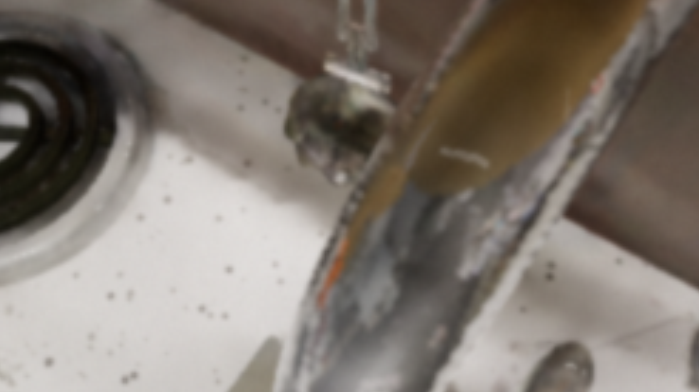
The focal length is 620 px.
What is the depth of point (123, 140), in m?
0.26
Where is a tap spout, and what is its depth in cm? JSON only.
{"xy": [555, 35], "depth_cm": 4.8}
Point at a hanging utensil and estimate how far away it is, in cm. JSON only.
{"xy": [339, 100], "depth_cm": 18.1}
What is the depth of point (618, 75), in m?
0.05
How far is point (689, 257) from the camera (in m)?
0.23
